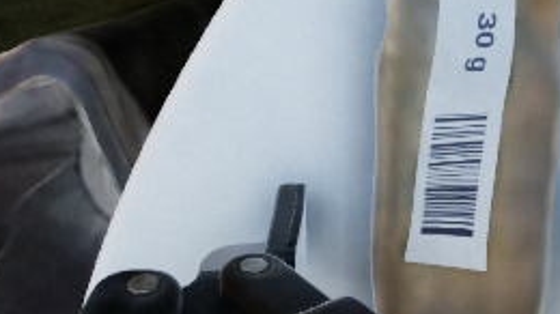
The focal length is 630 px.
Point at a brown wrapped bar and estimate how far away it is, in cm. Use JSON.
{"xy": [464, 44], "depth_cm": 12.7}
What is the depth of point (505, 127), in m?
0.137
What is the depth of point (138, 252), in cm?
16.4
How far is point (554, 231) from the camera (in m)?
0.166
